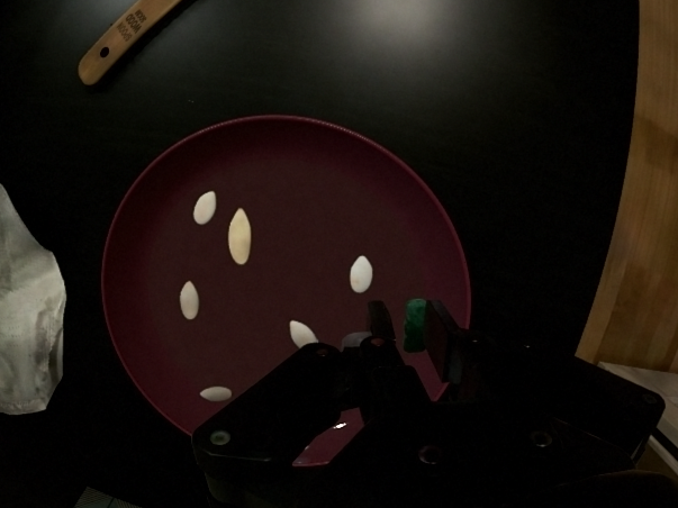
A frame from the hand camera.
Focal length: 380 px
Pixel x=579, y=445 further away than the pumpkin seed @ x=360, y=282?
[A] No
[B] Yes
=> [A]
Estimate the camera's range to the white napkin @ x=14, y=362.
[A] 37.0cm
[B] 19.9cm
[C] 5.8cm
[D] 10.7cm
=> [B]
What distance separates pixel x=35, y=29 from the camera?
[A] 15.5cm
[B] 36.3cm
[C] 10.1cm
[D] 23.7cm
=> [A]
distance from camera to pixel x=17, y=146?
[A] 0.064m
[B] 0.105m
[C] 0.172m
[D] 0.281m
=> [C]
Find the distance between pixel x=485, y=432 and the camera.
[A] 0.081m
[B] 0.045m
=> [A]
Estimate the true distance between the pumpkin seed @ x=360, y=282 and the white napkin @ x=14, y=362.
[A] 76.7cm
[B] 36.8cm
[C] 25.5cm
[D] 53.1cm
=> [C]
